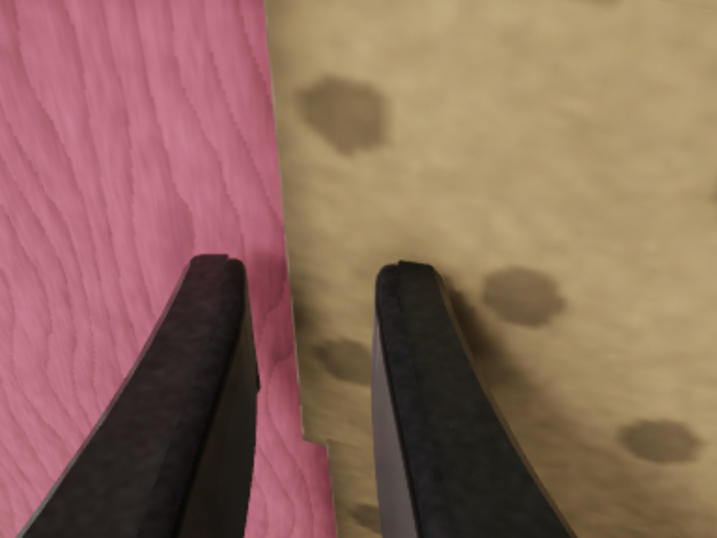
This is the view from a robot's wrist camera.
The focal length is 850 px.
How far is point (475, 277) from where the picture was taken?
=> 8.5 cm.
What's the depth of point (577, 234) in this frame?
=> 7.7 cm.
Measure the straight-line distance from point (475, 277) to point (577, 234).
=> 1.2 cm.
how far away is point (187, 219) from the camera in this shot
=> 9.9 cm.
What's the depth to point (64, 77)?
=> 8.9 cm.
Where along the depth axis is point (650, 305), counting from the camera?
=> 8.0 cm.
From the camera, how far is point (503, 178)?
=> 7.5 cm.
